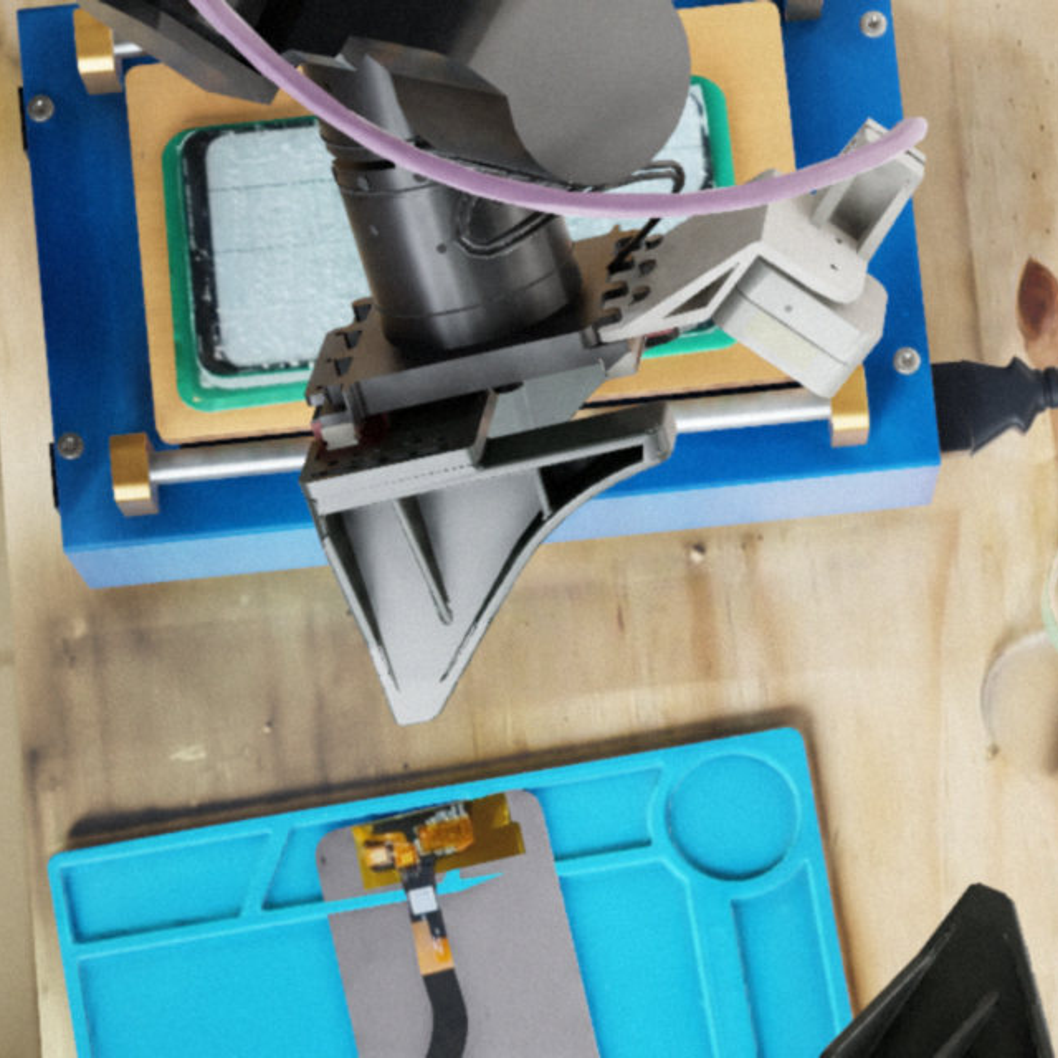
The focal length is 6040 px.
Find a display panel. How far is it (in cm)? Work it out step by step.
Pixel: (463, 956)
Edges: (340, 970), (567, 920)
Size in pixels = √((567 − 340)² + (970 − 920)²) = 232 px
Real size ≈ 7.2 cm
Depth = focal length × real size ÷ size in pixels = 6040 × 7.2 ÷ 232 = 187.4 cm
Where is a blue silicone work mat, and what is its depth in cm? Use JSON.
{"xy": [200, 953], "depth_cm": 188.3}
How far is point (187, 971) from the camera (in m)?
1.88
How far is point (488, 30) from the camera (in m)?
1.53
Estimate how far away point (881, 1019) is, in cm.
154.2
